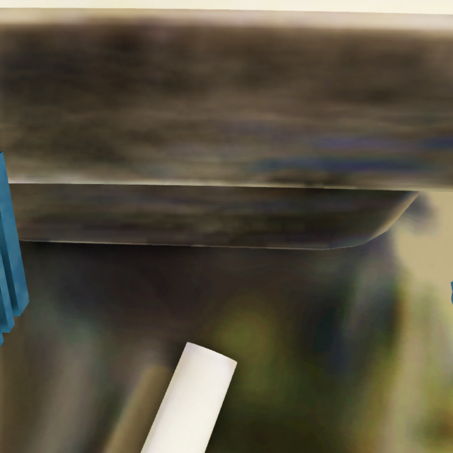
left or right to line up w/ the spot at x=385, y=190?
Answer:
right
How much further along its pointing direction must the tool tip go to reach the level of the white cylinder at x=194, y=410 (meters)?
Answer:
0.032
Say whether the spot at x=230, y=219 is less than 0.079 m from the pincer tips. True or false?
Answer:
true
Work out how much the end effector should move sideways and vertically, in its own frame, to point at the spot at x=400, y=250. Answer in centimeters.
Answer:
right: 5.2 / down: 4.0
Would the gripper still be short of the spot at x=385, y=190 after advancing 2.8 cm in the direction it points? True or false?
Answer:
true
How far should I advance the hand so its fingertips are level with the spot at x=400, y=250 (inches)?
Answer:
2.9
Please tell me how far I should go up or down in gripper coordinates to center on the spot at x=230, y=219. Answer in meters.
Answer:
down: 0.017
